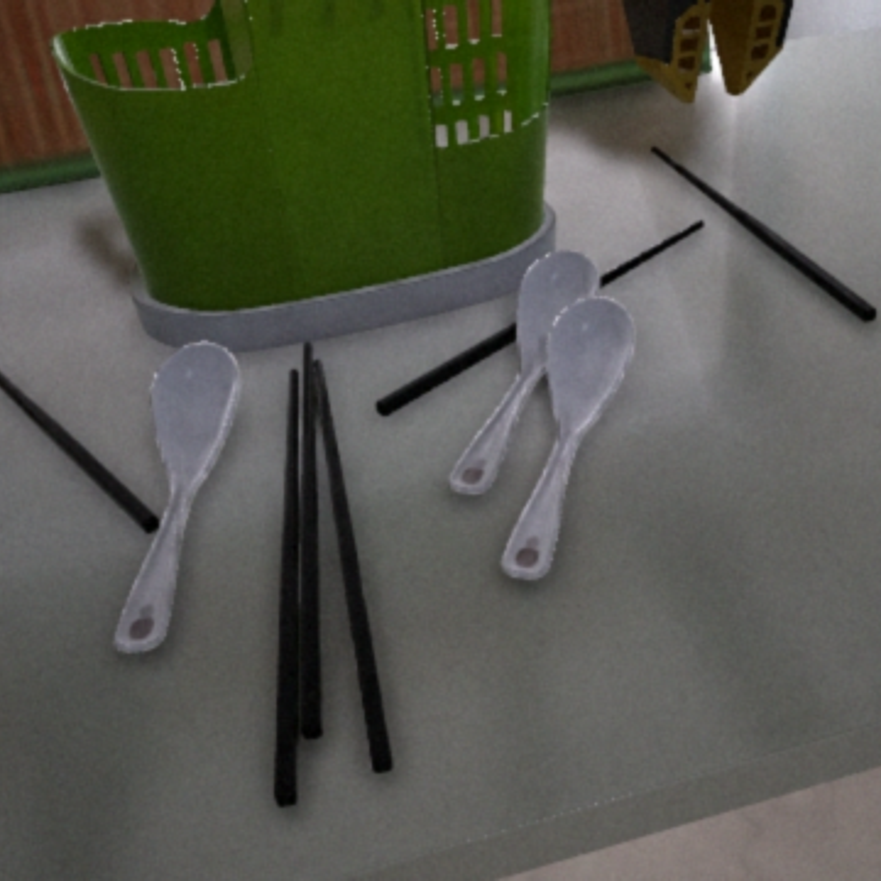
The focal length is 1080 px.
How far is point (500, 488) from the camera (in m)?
0.44
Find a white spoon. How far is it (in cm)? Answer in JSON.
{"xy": [488, 451], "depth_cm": 44.8}
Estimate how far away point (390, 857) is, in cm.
30.8
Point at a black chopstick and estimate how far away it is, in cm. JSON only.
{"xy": [116, 490], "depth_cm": 44.1}
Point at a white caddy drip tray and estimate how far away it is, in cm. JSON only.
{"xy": [378, 299], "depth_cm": 53.6}
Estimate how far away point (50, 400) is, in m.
0.51
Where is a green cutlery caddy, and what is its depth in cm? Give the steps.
Location: (282, 209)
Edges: (103, 181), (550, 93)
Size in pixels = √((550 − 103)² + (181 − 93)²) = 456 px
Real size ≈ 23.0 cm
Depth = focal length × real size / size in pixels = 1080 × 23.0 / 456 = 54.5 cm
